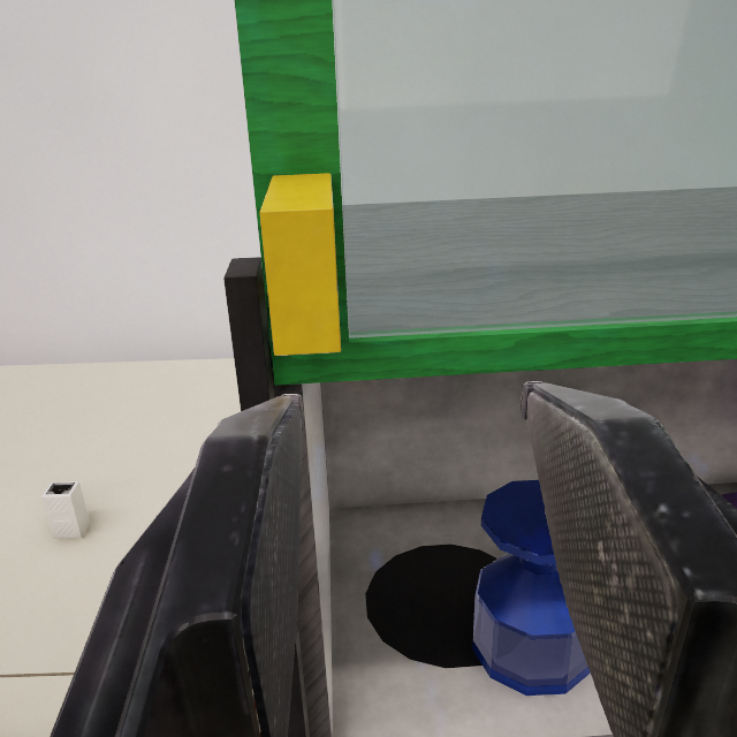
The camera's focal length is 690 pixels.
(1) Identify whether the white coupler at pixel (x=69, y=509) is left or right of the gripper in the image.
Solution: left
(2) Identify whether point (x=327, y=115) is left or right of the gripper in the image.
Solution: left
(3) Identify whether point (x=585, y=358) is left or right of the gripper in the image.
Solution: right
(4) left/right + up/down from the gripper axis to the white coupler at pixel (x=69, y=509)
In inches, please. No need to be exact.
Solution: left: 8 in / down: 10 in
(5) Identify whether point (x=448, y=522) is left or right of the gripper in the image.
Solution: right
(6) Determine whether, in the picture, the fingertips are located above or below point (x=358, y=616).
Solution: above
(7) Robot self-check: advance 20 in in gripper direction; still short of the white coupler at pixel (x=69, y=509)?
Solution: no
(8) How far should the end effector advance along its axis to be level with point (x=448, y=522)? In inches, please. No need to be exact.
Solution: about 7 in
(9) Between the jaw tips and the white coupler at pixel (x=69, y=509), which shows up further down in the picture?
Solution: the white coupler at pixel (x=69, y=509)
